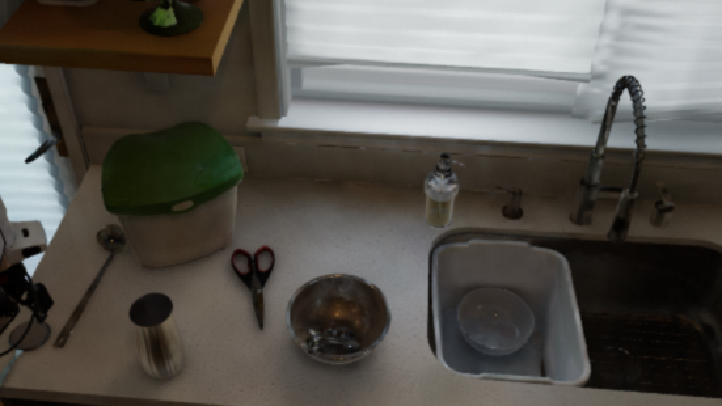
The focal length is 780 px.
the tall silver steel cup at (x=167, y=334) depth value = 1.37 meters
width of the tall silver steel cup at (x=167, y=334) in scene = 0.08 meters
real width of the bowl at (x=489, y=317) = 0.17 meters
